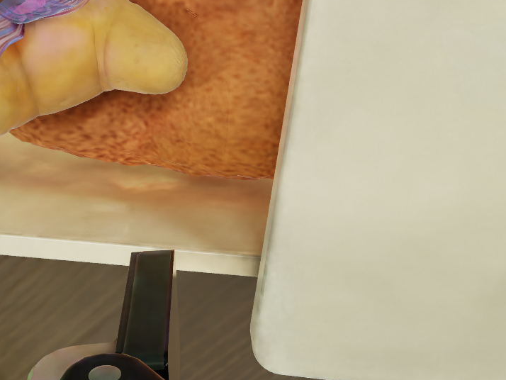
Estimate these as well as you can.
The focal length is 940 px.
- In the wrist cam, what up/down offset separates the end effector's pointing axis from the spot at (91, 52)? Use cm.
= 2.9 up
- What about the spot at (132, 45), within 11 centimeters of the jaw tips? Yes or no?
= yes
- Distance from the jaw tips to the spot at (91, 52) along the approach axis? Use cm. Number only.
= 4.9
- For alignment with the spot at (91, 52), would you move the gripper left or right?
= left
